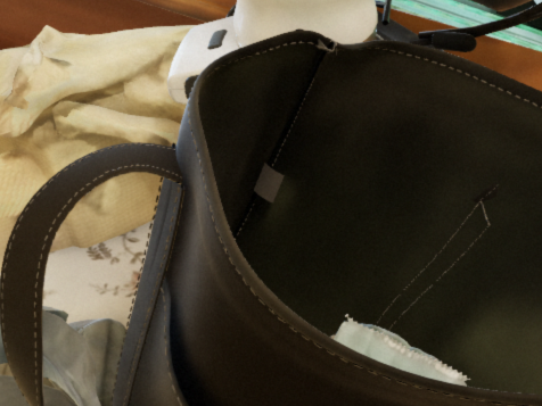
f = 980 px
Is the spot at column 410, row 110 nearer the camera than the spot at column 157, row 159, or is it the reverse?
the spot at column 157, row 159
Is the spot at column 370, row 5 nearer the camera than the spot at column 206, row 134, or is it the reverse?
the spot at column 206, row 134
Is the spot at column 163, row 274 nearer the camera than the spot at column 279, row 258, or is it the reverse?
the spot at column 163, row 274
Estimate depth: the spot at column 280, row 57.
~517 mm
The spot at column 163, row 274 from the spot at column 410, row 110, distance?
~193 mm
